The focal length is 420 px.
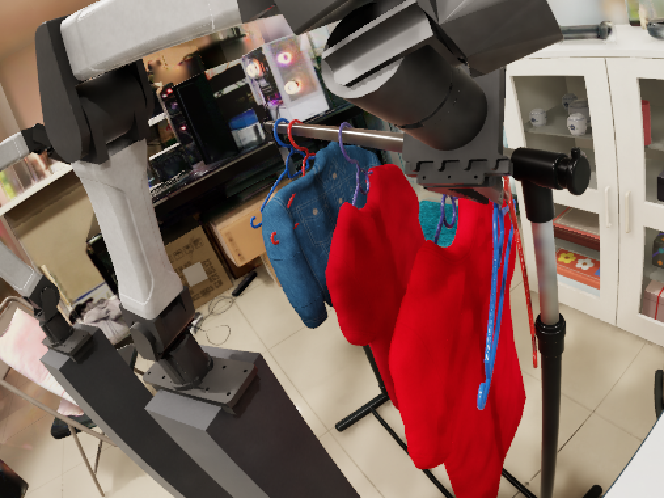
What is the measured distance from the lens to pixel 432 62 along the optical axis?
0.199 m

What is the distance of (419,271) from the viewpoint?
41.7 centimetres

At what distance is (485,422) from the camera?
0.577 m

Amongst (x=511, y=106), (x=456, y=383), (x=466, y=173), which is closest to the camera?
(x=466, y=173)

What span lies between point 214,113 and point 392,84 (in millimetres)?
1865

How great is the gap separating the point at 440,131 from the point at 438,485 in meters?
1.047

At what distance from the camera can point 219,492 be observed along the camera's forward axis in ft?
3.512

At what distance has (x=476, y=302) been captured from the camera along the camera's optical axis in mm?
513

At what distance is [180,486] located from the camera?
3.150ft

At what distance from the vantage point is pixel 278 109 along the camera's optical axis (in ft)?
6.956

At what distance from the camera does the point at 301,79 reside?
1984mm

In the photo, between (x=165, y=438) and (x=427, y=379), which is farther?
(x=165, y=438)

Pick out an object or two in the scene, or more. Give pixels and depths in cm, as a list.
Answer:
- hanger [497, 245]: 38.4 cm
- black computer [214, 133]: 193.0 cm

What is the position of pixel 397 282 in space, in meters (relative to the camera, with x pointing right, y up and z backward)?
(0.111, -0.057, -0.710)

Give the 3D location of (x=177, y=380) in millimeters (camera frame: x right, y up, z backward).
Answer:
(-207, -174, -520)

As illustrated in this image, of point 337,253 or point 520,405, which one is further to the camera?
point 520,405

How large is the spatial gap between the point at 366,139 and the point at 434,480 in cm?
92.6

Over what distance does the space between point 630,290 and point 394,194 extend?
0.874 m
